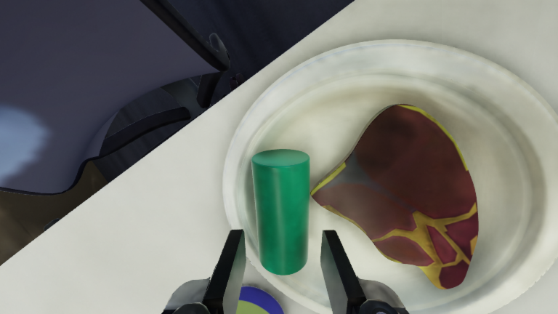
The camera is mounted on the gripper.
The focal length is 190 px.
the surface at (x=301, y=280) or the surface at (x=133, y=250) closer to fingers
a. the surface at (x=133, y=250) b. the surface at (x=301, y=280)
b
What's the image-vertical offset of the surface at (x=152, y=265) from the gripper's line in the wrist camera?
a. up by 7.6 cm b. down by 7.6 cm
b
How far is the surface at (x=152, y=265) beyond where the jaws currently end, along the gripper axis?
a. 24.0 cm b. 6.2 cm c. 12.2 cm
b
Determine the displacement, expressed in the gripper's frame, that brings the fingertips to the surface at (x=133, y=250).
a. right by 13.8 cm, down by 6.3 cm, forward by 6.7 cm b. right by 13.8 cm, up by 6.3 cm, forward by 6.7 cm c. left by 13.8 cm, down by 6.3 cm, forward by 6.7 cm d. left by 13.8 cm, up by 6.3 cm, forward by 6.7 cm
c
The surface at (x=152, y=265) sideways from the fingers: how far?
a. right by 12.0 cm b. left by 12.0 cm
b
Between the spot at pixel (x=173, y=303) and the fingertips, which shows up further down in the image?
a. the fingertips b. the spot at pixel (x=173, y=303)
b
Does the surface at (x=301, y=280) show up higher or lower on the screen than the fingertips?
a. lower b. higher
a
